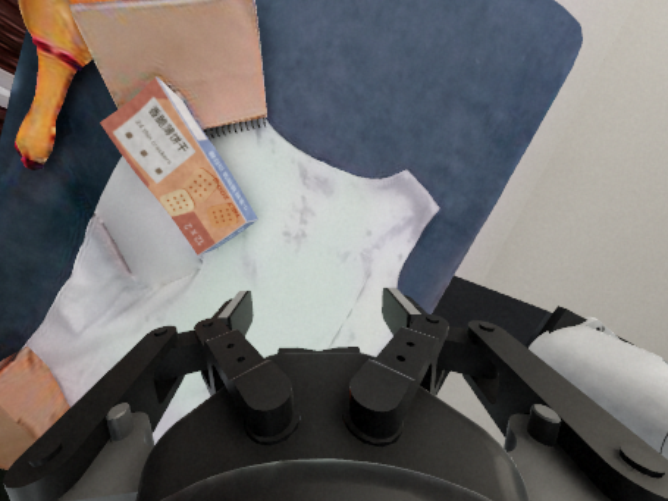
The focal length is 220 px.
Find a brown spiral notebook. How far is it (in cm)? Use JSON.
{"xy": [122, 40], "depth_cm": 25.9}
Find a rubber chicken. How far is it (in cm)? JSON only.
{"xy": [41, 13], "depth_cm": 23.9}
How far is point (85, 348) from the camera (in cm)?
35.5
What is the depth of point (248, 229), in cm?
33.6
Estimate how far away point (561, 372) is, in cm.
33.9
